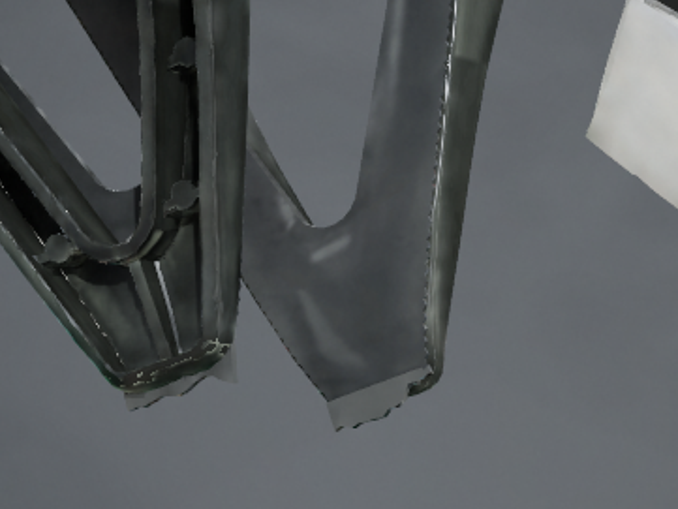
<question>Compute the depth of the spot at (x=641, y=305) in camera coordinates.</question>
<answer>1.67 m</answer>
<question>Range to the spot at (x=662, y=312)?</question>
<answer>1.67 m</answer>
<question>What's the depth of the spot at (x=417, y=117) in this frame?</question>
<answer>0.47 m</answer>
